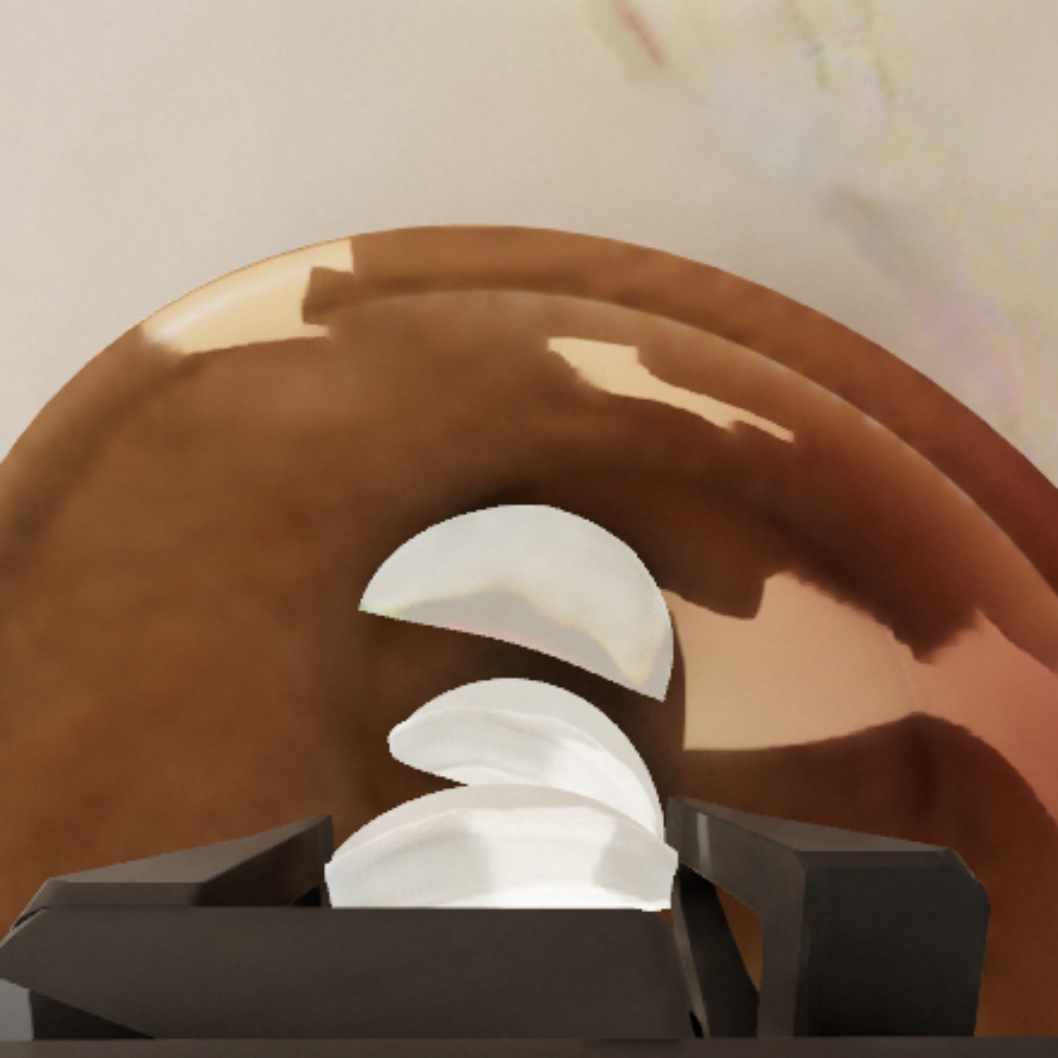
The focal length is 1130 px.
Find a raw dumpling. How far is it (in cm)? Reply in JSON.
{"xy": [547, 578], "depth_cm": 22.5}
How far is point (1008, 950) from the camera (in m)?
0.20
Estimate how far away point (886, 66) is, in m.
0.20
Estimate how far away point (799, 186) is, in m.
0.21
